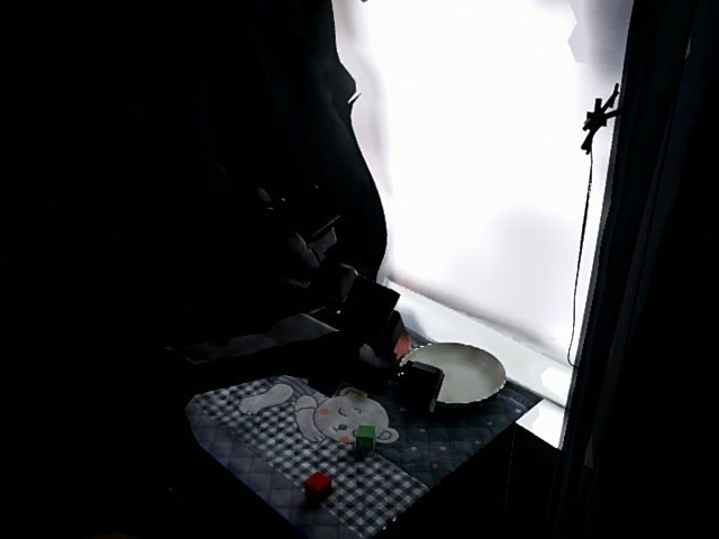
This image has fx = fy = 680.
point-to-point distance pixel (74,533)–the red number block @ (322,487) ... 46 cm.
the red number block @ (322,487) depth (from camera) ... 100 cm.
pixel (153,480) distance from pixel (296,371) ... 18 cm.
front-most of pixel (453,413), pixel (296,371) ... Pixel (296,371).
